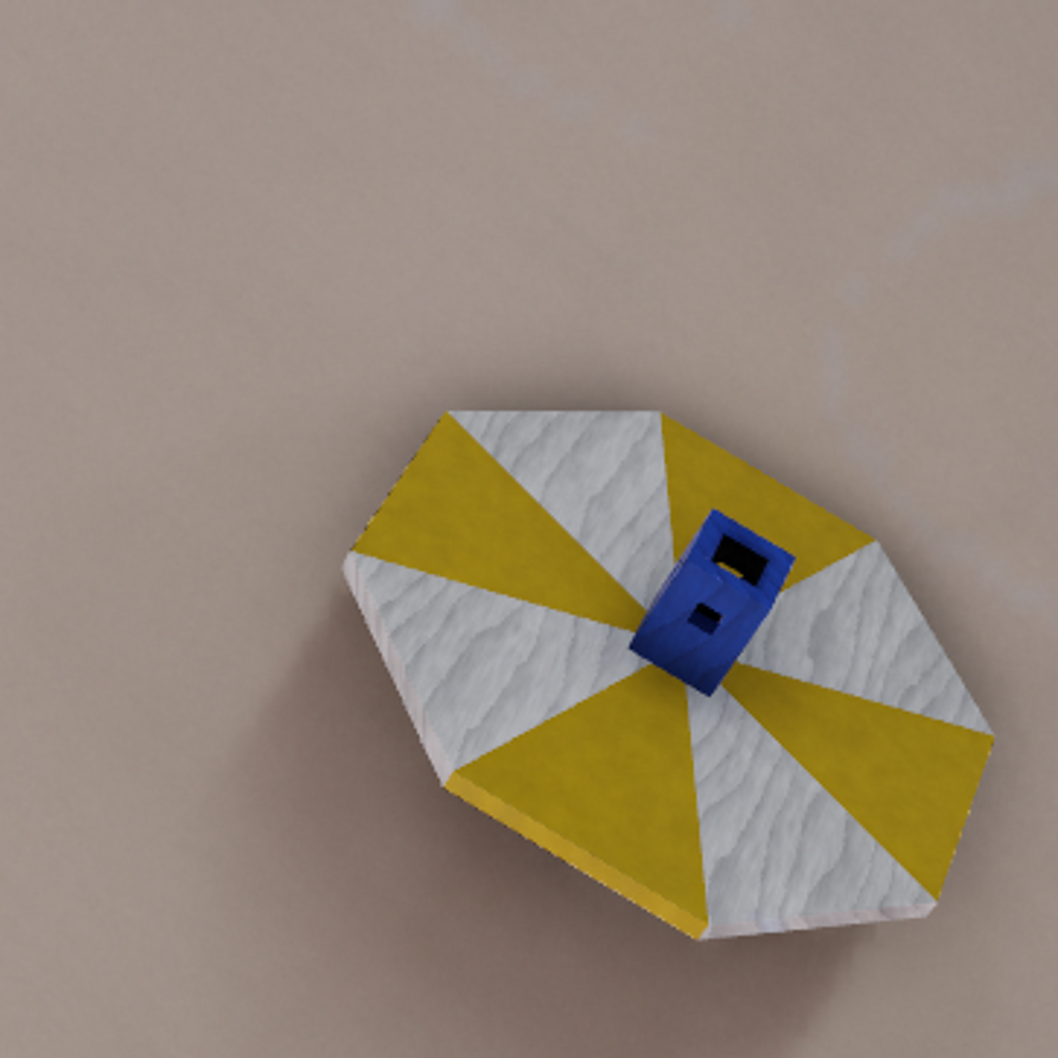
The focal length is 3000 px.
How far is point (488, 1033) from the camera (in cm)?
49.9
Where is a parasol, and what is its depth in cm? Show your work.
Location: (552, 642)
Edge pixels: (384, 499), (958, 843)
Apparent span = sqrt((958 - 384)^2 + (843 - 499)^2) = 669 px
True span ≈ 10.4 cm
Distance = focal length * true span / apparent span = 3000 * 10.4 / 669 = 46.6 cm
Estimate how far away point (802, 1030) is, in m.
0.501
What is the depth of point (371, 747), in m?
0.506
